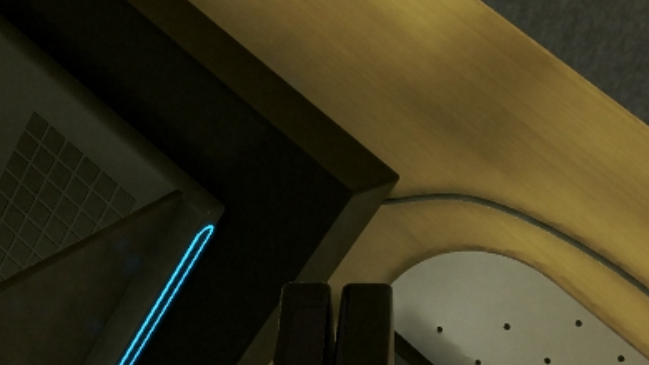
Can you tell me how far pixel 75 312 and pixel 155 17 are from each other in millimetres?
226

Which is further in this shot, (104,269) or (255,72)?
(255,72)

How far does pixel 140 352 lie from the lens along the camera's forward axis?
2.328 ft

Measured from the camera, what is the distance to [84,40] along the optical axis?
0.69m

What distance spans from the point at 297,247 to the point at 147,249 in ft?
0.35

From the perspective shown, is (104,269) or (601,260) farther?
(601,260)

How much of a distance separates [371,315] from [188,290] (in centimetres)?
56.4

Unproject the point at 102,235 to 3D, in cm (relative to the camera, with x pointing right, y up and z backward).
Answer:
(-13.1, -3.1, -54.4)

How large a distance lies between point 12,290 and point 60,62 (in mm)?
280

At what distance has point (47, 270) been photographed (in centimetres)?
49.9

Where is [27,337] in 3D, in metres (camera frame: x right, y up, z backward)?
(-0.173, -0.090, -0.542)

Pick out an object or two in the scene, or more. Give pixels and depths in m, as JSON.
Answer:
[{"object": "laptop", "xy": [54, 249], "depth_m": 0.702}]

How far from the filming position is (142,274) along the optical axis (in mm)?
669

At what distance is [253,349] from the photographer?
0.69 m

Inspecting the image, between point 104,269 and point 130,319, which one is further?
point 130,319

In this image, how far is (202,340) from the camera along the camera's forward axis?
0.68 metres

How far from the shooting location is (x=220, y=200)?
2.158ft

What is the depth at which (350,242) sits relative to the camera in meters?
0.70
